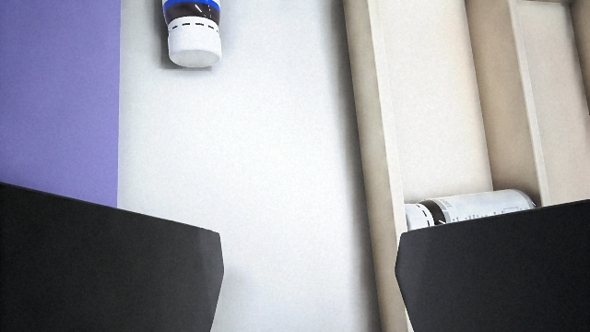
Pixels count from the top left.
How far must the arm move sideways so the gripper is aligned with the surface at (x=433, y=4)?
Right 7.7 centimetres
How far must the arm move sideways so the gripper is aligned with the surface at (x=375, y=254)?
Right 3.6 centimetres
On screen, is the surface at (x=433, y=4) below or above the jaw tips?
Above
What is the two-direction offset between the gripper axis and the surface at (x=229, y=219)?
Left 3.3 centimetres, down 4.6 centimetres
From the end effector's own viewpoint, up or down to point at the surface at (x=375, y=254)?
Down
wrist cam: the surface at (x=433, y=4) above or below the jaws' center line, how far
Up 3.5 centimetres
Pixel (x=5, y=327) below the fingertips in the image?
Yes
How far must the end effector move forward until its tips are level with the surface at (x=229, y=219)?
7.1 centimetres
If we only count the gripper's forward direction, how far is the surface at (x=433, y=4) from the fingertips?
16.9 centimetres
